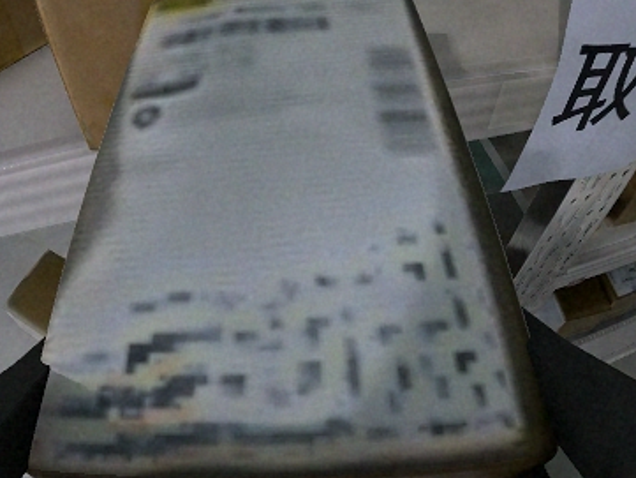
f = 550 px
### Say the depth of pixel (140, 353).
3.1 inches

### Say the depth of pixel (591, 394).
2.6 inches

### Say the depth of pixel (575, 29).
11.1 inches

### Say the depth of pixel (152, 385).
3.0 inches

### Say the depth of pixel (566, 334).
38.3 inches

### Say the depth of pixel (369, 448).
2.8 inches

